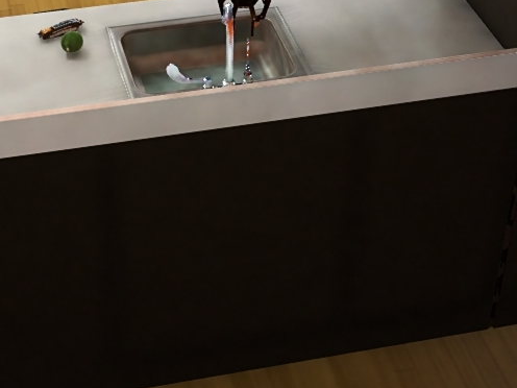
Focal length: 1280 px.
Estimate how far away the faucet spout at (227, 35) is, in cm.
320.0
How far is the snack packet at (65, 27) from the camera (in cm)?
350.6
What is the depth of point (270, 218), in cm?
327.5
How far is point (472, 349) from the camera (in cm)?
363.9
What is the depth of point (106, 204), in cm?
313.1
